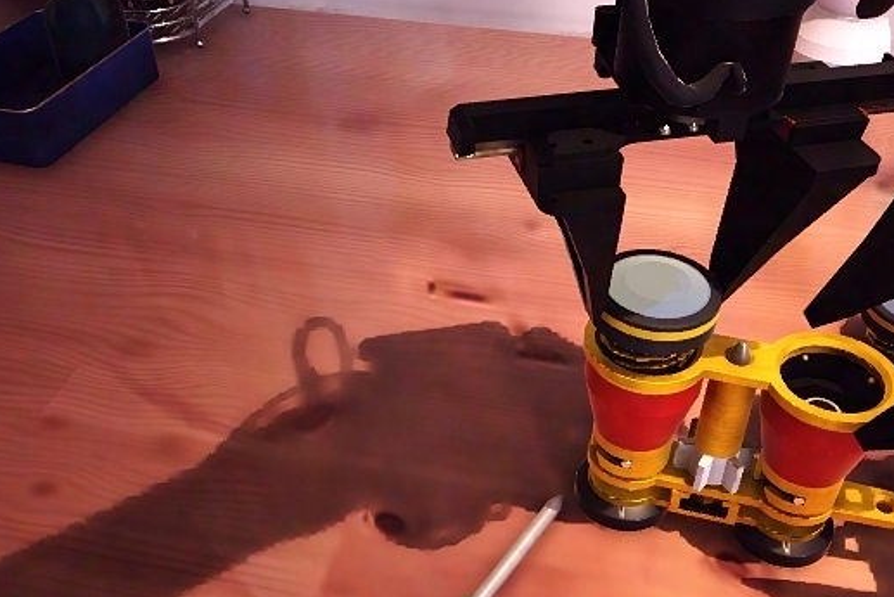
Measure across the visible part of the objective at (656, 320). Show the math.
Real size ≈ 5.2 cm
Edges: (642, 371), (676, 254)
Size in the image = √((676 − 642)² + (371 − 254)²) = 122 px
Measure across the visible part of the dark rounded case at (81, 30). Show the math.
Real size ≈ 6.0 cm
Edges: (50, 40), (126, 18)
Size in the image = √((126 − 50)² + (40 − 18)²) = 79 px
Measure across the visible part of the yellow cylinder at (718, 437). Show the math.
Real size ≈ 3.0 cm
Edges: (688, 431), (755, 445)
Size in the image = √((755 − 688)² + (445 − 431)²) = 68 px
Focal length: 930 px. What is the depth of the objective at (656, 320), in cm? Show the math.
Distance = focal length × real size / size in the image = 930 × 5.2 / 122 = 39.6 cm
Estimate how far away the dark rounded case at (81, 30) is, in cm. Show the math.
Distance = focal length × real size / size in the image = 930 × 6.0 / 79 = 70.6 cm
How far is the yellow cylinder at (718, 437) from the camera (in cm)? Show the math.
Distance = focal length × real size / size in the image = 930 × 3.0 / 68 = 41.0 cm
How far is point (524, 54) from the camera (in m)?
0.84
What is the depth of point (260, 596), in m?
0.41
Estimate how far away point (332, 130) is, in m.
0.73
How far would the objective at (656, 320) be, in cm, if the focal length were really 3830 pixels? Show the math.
Distance = focal length × real size / size in the image = 3830 × 5.2 / 122 = 163.2 cm
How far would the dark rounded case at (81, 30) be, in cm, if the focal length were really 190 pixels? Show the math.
Distance = focal length × real size / size in the image = 190 × 6.0 / 79 = 14.4 cm
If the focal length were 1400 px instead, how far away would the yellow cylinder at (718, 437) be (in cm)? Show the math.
Distance = focal length × real size / size in the image = 1400 × 3.0 / 68 = 61.8 cm
